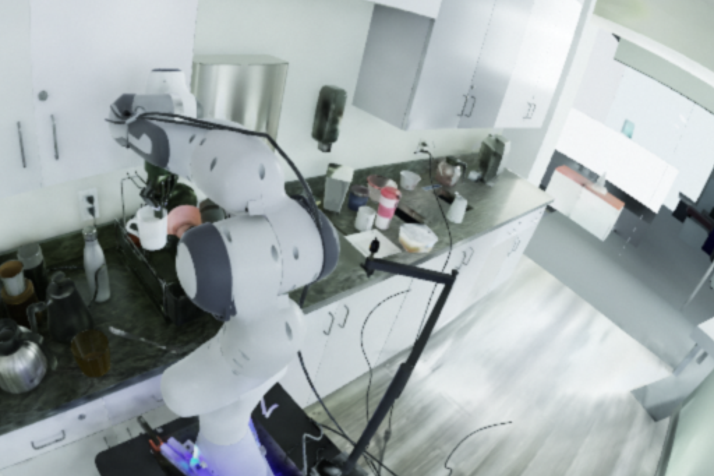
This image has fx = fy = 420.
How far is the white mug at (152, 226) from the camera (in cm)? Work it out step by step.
Physical size ≈ 9.3 cm
Opposite edges: (139, 240), (167, 212)
Size in the image = √((167 - 139)² + (240 - 212)²) = 40 px
Depth = focal length · physical size / size in the image = 420 · 9.3 / 40 = 97.7 cm
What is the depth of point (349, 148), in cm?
198.2
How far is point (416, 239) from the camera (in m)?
1.699
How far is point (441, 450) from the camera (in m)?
1.900
